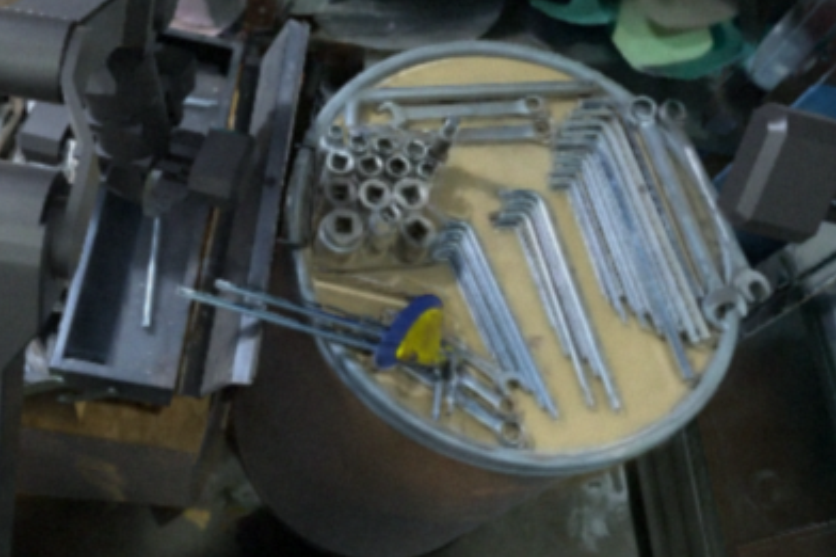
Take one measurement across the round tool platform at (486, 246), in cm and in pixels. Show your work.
True size ≈ 40.1 cm
Edge pixels: (395, 55), (594, 470)
Size in the image = √((594 − 395)² + (470 − 55)²) = 460 px
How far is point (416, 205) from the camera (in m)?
0.771
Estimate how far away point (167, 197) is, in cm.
74.0
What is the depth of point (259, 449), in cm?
112.2
